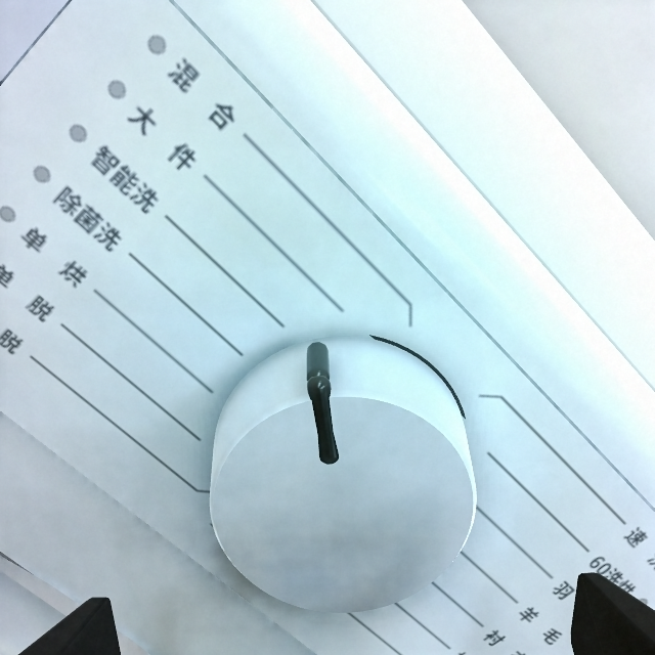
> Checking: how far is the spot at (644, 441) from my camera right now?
The distance between the camera and the spot at (644, 441) comes out to 15 cm.
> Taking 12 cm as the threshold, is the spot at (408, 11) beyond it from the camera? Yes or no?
Yes.
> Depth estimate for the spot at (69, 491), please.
The spot at (69, 491) sits 16 cm from the camera.
